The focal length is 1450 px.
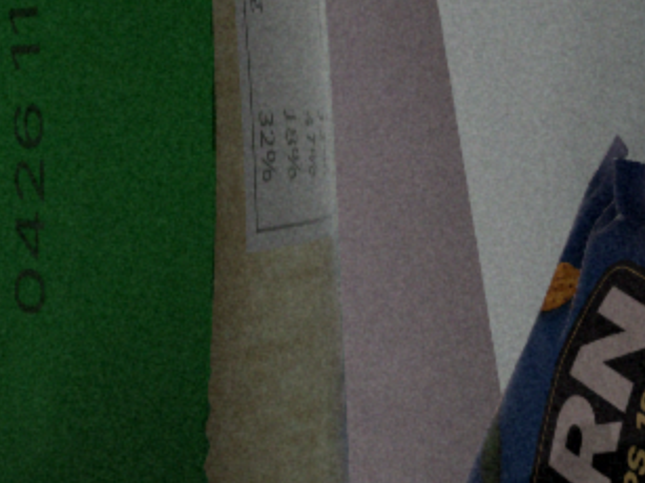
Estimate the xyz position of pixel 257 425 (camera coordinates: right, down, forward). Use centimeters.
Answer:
(-0.6, 1.8, 14.4)

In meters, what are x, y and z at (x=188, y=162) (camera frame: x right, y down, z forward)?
(-0.011, -0.006, 0.115)

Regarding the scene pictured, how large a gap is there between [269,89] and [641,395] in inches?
11.33

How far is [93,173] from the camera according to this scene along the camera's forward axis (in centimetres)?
12.4

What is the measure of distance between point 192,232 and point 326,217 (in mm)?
48

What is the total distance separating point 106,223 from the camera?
123 millimetres

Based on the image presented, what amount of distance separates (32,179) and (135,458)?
0.089 ft

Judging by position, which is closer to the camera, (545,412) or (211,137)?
(211,137)

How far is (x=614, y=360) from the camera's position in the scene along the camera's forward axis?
42.4cm

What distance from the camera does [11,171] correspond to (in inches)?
5.18

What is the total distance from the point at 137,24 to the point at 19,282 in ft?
0.09

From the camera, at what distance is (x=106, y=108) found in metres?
0.12

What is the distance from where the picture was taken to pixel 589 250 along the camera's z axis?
1.500ft

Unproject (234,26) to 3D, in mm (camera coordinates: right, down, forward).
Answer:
(-8, -21, 139)

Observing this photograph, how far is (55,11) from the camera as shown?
12.6 cm

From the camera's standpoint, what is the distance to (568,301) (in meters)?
0.46

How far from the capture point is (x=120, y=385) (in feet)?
0.40

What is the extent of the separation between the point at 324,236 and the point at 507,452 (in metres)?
0.32
